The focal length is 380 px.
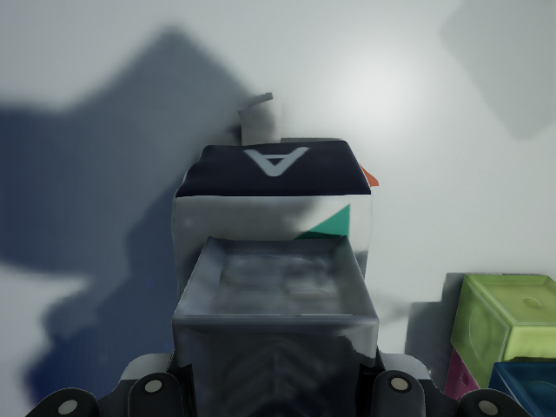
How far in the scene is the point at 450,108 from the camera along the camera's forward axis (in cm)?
20.6

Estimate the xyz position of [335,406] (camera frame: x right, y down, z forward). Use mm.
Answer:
(17, 58, 111)

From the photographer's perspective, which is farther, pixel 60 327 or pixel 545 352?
pixel 60 327

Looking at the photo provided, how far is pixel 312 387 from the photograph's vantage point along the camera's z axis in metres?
0.107

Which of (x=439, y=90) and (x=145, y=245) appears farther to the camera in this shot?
(x=145, y=245)

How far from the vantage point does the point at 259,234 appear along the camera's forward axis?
14.2 centimetres

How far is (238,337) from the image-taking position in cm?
10.3

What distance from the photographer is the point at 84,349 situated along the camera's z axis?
10.37 inches

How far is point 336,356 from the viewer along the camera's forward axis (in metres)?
0.104

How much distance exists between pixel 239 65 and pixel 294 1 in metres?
0.041

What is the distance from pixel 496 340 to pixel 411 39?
0.556 ft

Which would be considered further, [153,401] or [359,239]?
[359,239]

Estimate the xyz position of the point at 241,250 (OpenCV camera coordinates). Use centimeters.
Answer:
(-1.4, 1.6, 14.1)

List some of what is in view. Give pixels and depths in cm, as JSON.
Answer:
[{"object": "grey block", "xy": [257, 340], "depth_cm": 10.4}, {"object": "soft block", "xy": [248, 201], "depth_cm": 13.8}]

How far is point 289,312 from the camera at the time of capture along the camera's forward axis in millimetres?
107

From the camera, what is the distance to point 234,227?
14.1 cm

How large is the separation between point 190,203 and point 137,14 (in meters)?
0.114

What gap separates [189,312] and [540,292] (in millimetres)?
224
